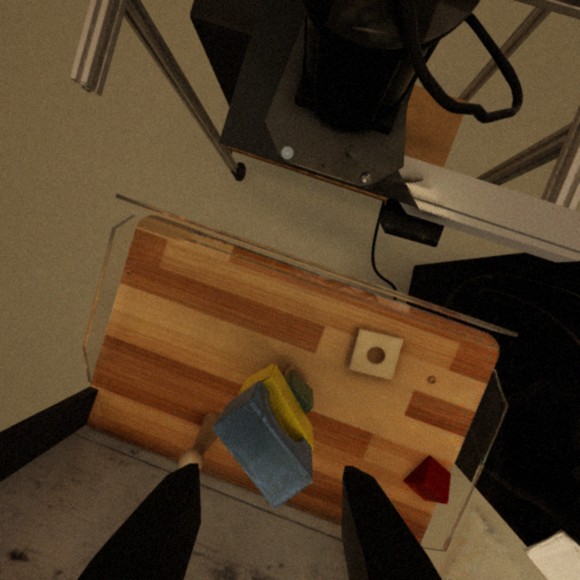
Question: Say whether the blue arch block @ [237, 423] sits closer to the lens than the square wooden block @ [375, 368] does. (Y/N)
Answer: Y

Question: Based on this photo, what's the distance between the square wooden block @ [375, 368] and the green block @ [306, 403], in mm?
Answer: 83 mm

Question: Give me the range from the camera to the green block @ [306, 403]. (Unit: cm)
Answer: 19.6 cm

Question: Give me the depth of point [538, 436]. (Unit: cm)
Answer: 28.4 cm

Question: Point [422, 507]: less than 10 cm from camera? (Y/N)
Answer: N

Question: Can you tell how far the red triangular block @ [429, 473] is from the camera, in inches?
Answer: 9.3 in

